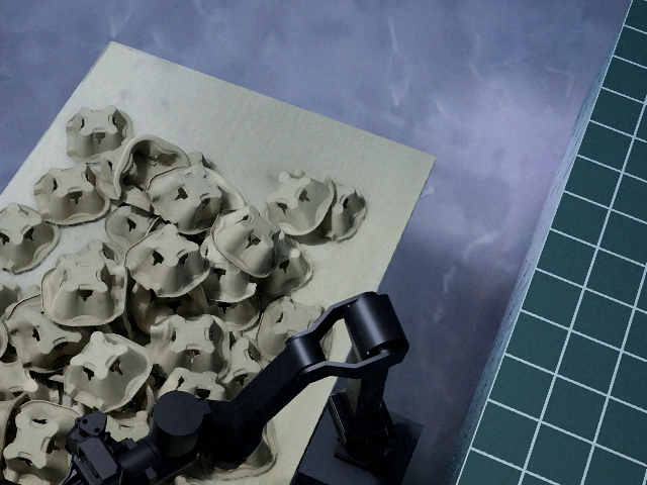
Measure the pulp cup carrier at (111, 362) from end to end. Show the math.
True span: about 11.2 cm
Opposite edges: (89, 407), (125, 337)
Apparent span = sqrt((125 - 89)^2 + (407 - 337)^2) = 79 px
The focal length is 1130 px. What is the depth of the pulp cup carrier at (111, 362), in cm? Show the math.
Depth = focal length * true span / apparent span = 1130 * 11.2 / 79 = 160.2 cm
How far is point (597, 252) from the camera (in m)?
2.213
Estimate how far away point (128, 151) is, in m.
1.681
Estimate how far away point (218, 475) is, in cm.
156.8
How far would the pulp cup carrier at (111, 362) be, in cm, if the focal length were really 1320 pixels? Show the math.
Depth = focal length * true span / apparent span = 1320 * 11.2 / 79 = 187.1 cm
